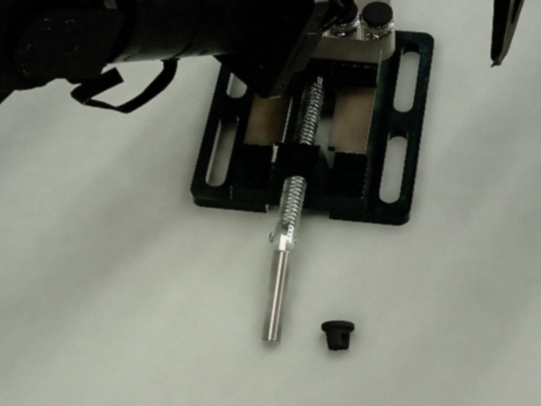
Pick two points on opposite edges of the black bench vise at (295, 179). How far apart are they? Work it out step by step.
Real size ≈ 13.6 cm
Endpoints: (195, 165), (413, 196)
Size in pixels = √((413 - 195)² + (196 - 165)²) = 220 px
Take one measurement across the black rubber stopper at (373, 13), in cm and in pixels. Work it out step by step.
Real size ≈ 1.9 cm
Endpoints: (361, 13), (392, 13)
Size in pixels = 392 - 361 = 31 px
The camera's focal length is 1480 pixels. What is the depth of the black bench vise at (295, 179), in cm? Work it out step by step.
Distance from the camera = focal length · real size / size in pixels = 1480 · 13.6 / 220 = 91.5 cm
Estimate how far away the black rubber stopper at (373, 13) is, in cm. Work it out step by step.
Distance from the camera = focal length · real size / size in pixels = 1480 · 1.9 / 31 = 90.7 cm
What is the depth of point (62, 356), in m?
0.859
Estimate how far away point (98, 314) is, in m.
0.873
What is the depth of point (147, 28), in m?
0.713
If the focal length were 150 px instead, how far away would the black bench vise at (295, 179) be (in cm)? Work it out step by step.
Distance from the camera = focal length · real size / size in pixels = 150 · 13.6 / 220 = 9.3 cm
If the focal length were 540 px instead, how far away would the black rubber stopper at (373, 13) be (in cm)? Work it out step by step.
Distance from the camera = focal length · real size / size in pixels = 540 · 1.9 / 31 = 33.1 cm
